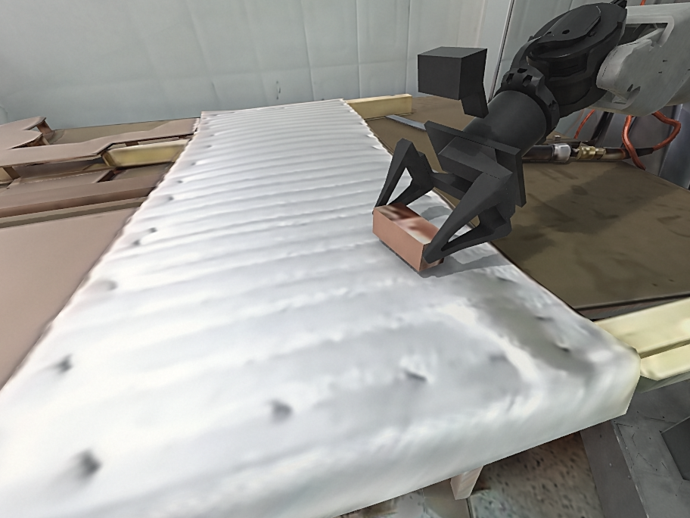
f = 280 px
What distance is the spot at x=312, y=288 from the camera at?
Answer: around 25.7 cm
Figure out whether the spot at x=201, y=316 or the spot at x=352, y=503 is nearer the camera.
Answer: the spot at x=352, y=503
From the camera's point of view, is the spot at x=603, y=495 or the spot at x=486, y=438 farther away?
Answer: the spot at x=603, y=495
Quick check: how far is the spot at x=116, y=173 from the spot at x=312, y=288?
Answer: around 80.0 cm
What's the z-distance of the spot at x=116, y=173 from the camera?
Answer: around 76.6 cm
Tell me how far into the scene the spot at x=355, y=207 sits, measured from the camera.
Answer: around 37.7 cm
